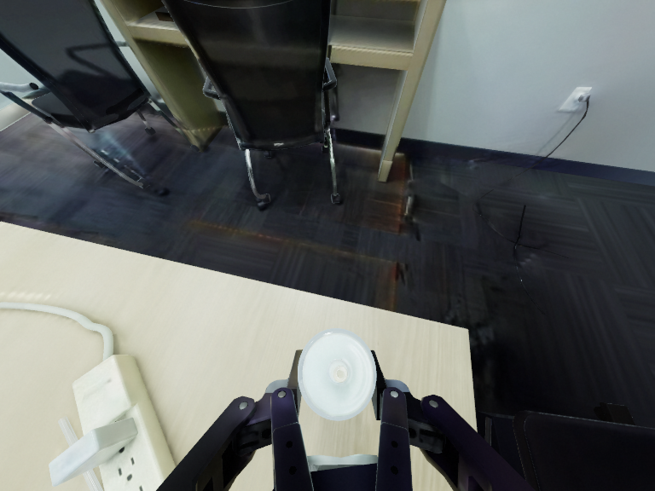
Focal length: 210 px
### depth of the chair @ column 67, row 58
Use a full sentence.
The chair @ column 67, row 58 is at a depth of 34.9 inches.

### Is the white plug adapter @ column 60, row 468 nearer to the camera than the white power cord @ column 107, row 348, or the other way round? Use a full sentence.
Checking the white power cord @ column 107, row 348 against the white plug adapter @ column 60, row 468, the one with less depth is the white plug adapter.

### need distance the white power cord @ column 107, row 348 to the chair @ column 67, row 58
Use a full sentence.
Going straight from the white power cord @ column 107, row 348 to the chair @ column 67, row 58 covers 54.7 inches.

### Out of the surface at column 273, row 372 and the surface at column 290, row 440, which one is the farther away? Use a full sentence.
Given the surface at column 273, row 372 and the surface at column 290, row 440, the farther one from the lens is the surface at column 273, row 372.

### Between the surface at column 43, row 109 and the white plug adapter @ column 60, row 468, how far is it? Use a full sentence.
The white plug adapter @ column 60, row 468 and the surface at column 43, row 109 are 68.8 inches apart.

